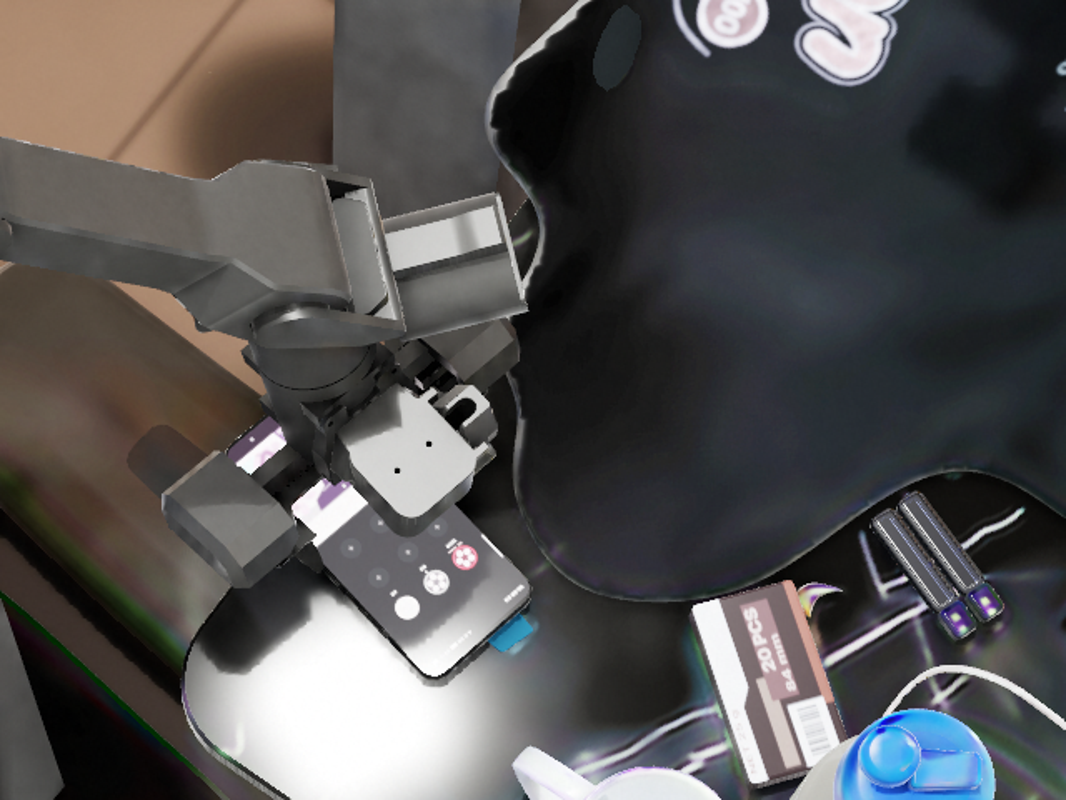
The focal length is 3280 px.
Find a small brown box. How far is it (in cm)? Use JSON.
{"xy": [775, 695], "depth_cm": 163.1}
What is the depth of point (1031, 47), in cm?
170.2
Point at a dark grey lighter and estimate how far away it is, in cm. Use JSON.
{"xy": [940, 535], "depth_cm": 167.0}
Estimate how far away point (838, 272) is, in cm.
168.1
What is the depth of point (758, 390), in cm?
167.8
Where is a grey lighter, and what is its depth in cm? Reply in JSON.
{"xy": [900, 549], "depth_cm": 166.7}
